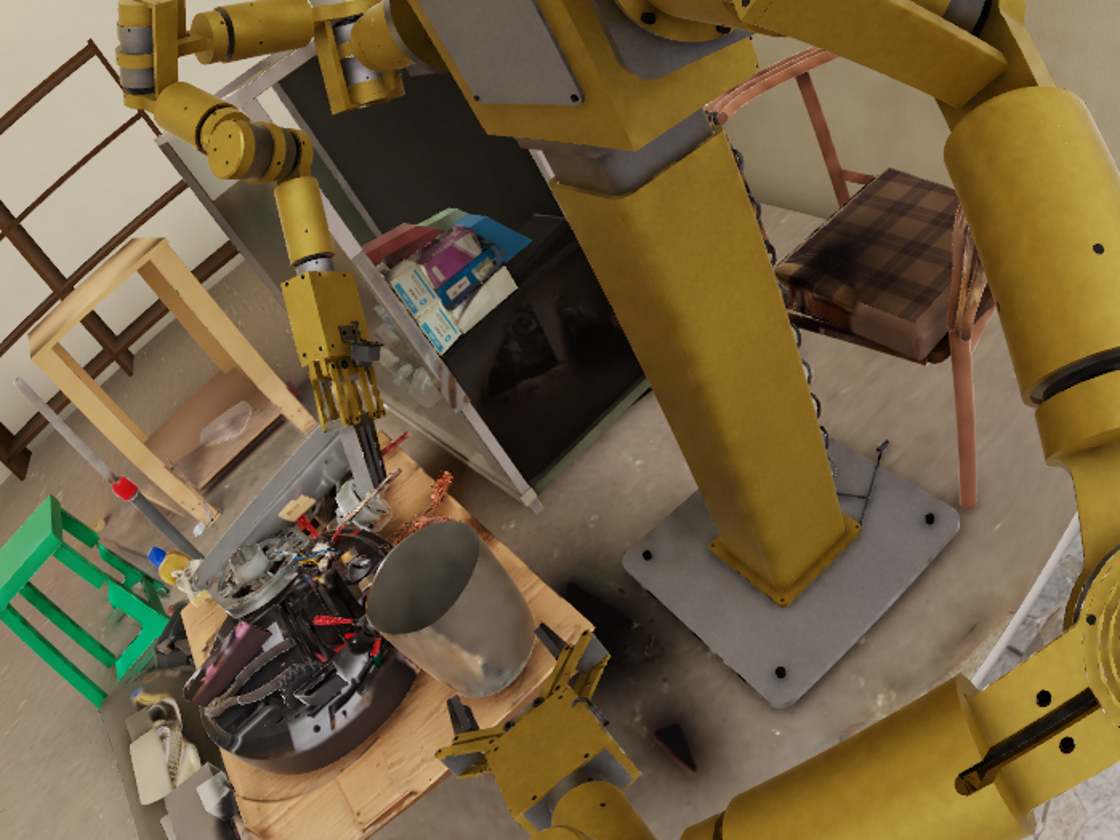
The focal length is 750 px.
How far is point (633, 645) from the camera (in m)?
1.260
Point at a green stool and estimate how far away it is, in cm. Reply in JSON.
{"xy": [5, 563], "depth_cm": 162.1}
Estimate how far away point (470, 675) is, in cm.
71.6
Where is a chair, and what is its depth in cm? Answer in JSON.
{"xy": [960, 343], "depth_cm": 87.2}
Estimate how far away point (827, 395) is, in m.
1.422
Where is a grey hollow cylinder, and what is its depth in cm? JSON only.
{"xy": [414, 601], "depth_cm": 78.0}
